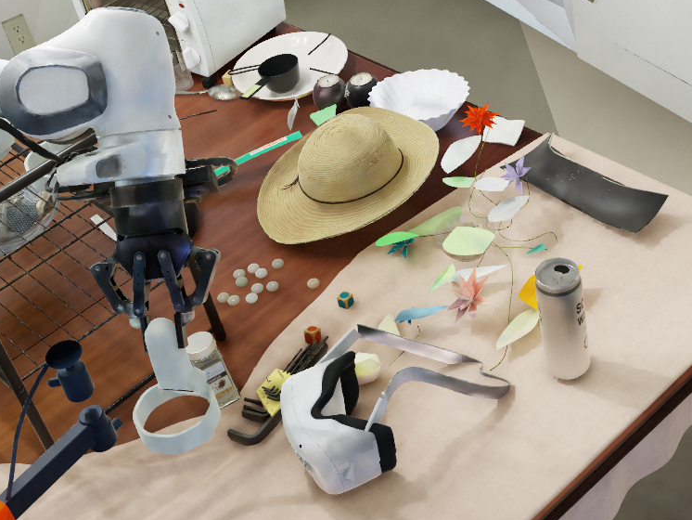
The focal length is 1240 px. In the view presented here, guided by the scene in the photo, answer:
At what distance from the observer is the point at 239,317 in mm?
1833

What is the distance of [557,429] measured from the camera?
1.56 metres

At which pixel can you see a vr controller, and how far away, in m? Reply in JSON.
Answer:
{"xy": [171, 369], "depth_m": 1.309}

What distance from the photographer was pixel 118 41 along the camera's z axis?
124.8 cm

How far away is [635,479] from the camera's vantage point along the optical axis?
1636 millimetres

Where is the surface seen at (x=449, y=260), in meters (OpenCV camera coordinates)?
(0.153, 0.001, 1.831)

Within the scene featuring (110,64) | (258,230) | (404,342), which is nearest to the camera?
(110,64)

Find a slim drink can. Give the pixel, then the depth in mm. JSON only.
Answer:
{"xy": [566, 358], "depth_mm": 1578}

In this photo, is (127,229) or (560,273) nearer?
(127,229)

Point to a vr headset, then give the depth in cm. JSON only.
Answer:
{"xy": [319, 442], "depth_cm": 150.0}

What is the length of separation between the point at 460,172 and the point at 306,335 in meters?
0.42

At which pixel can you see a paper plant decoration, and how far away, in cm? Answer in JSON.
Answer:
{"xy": [504, 210], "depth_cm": 178.8}

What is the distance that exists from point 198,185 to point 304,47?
1.04 metres

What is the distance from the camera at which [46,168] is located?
1.48 m

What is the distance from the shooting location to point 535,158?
1.92 metres

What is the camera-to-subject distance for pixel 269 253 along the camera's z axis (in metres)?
1.93

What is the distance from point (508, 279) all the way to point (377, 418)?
370 mm

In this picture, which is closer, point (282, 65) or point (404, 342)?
point (404, 342)

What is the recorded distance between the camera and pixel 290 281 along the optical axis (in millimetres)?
1869

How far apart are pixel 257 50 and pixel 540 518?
3.900 feet

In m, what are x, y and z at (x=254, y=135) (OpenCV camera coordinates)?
(-0.161, -0.220, 2.177)
